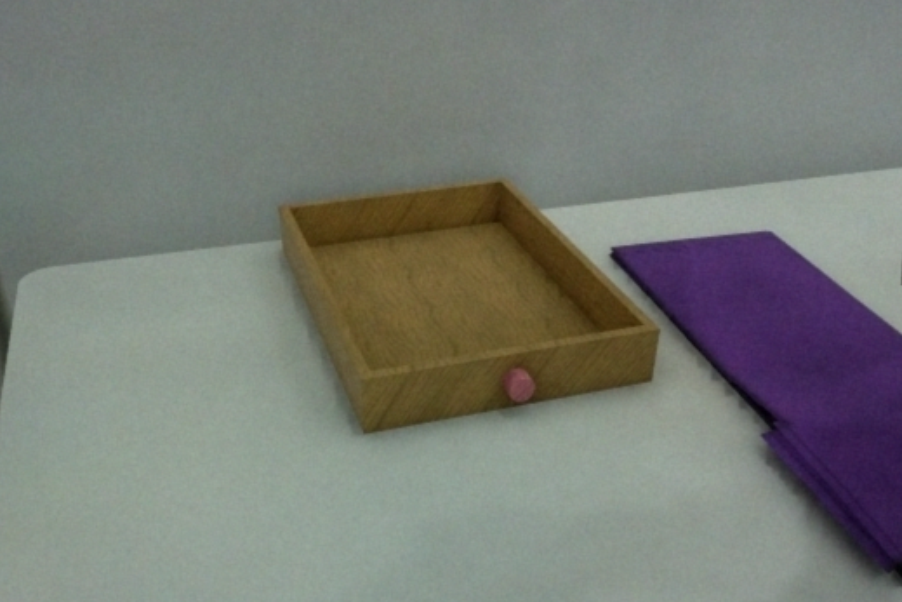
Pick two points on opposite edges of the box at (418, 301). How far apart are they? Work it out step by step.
Physical size ≈ 21.9 cm
Endpoints: (314, 321), (599, 269)
Size in pixels = sqrt((599 - 314)^2 + (321 - 269)^2) = 290 px
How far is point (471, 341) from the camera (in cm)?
72.1
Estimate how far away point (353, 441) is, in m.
0.628
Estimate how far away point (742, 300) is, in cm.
76.1
